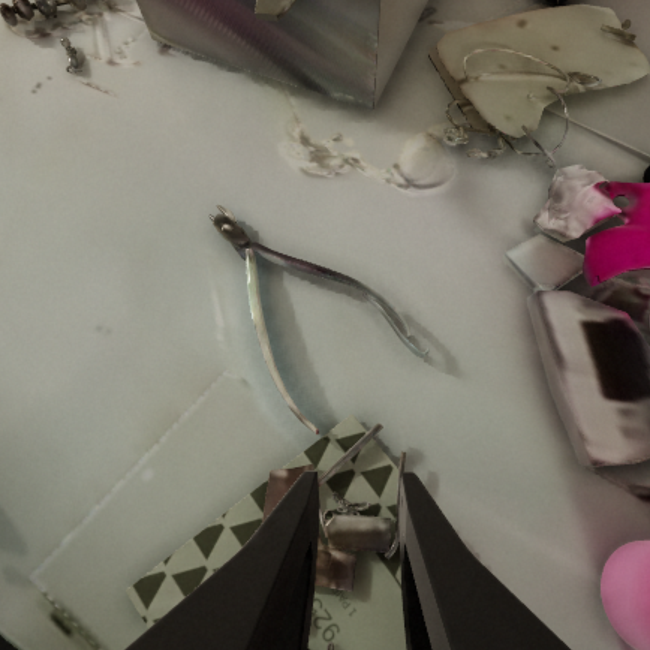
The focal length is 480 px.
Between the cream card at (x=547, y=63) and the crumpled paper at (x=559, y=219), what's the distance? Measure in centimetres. Estimated: 7.7 centimetres.
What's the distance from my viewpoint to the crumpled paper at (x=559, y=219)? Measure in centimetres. The camera is 19.0 centimetres from the crumpled paper at (x=559, y=219).
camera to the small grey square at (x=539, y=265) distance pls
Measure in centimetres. That's 19.0 centimetres.
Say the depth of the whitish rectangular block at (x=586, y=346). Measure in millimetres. The depth is 173 millimetres.
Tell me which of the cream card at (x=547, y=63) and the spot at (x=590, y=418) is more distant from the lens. Farther: the cream card at (x=547, y=63)
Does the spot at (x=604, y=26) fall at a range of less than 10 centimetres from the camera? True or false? false
